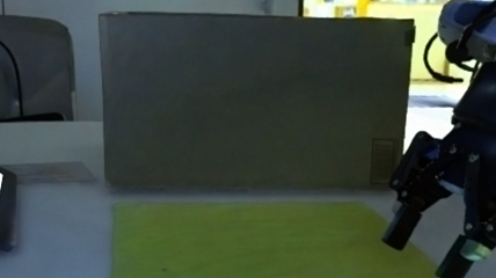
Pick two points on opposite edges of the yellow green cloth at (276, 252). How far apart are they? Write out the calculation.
Physical span ≈ 35.3 cm
Endpoints: (112, 256), (419, 250)
Span in pixels = √((419 − 112)² + (256 − 250)²) = 307 px
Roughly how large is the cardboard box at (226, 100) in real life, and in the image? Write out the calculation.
Physical span ≈ 45.4 cm
Endpoints: (103, 99), (407, 103)
Span in pixels = √((407 − 103)² + (103 − 99)²) = 304 px
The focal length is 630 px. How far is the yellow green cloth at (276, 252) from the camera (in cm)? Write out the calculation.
Distance from the camera = focal length × physical span ÷ span in pixels = 630 × 35.3 ÷ 307 = 72.4 cm
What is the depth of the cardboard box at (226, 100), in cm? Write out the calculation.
Distance from the camera = focal length × physical span ÷ span in pixels = 630 × 45.4 ÷ 304 = 94.1 cm
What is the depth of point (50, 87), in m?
1.61
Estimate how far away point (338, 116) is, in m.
0.94
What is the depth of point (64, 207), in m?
0.86
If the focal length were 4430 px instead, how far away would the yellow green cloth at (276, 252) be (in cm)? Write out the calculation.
Distance from the camera = focal length × physical span ÷ span in pixels = 4430 × 35.3 ÷ 307 = 509.4 cm
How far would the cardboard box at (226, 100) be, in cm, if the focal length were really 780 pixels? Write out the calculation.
Distance from the camera = focal length × physical span ÷ span in pixels = 780 × 45.4 ÷ 304 = 116.5 cm
